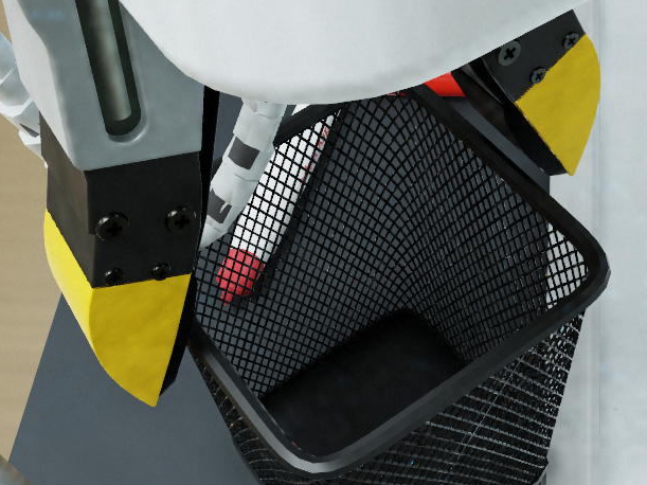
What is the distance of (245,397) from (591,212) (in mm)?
195

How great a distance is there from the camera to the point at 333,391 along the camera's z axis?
33.0 cm

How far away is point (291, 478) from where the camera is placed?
9.11 inches

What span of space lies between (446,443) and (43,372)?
0.610 ft

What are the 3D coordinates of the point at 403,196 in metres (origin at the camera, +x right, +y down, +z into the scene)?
(0.022, -0.013, 0.295)

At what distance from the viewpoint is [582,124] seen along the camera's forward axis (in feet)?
0.77

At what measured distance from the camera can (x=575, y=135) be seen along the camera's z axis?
0.772 ft

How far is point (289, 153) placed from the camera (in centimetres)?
39.7

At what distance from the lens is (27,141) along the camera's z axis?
0.771 ft

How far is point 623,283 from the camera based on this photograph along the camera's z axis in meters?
0.36

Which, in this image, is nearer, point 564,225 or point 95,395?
point 564,225

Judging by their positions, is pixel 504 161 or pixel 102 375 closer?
pixel 504 161

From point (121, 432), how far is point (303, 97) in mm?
268

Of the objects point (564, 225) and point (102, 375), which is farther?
point (102, 375)

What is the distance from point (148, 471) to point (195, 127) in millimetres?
195

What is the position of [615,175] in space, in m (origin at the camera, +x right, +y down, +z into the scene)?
(0.104, -0.024, 0.383)

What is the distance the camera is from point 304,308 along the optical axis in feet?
1.24
